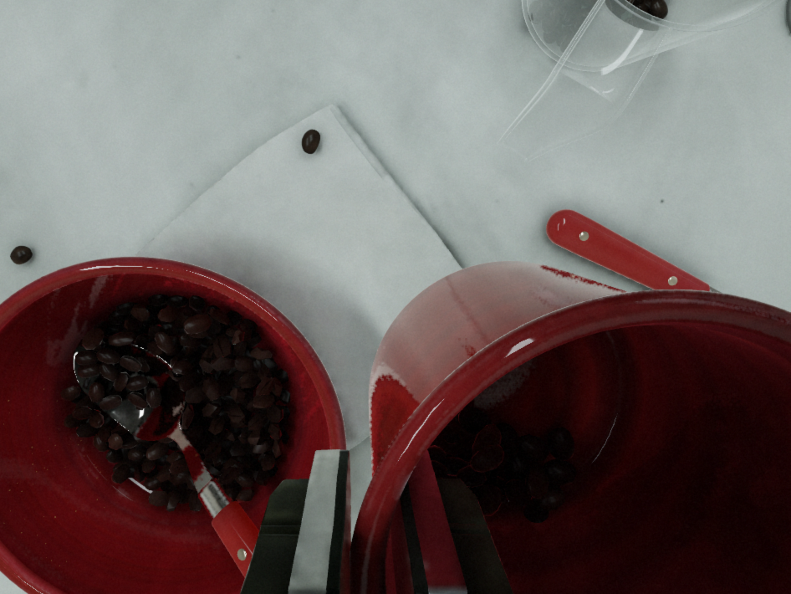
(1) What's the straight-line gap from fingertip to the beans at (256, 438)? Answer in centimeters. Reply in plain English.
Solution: The Euclidean distance from the gripper fingertips to the beans at (256, 438) is 17.0 centimetres.
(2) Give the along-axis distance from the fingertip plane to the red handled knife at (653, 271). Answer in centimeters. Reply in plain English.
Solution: Ignoring sideways offset, the red handled knife at (653, 271) is ahead of the fingertips along the approach axis by 15.6 centimetres.
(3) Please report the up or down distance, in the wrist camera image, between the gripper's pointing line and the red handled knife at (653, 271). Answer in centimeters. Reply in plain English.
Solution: In the gripper frame, the vertical correction needed to align with the red handled knife at (653, 271) is 1.8 centimetres up.
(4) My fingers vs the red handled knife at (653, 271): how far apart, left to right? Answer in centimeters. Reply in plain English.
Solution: The lateral offset of the red handled knife at (653, 271) from the gripper fingertips is 13.9 centimetres right.
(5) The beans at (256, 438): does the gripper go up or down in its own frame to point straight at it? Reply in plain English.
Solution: For pointing at the beans at (256, 438), the required vertical shift in the gripper frame is down.
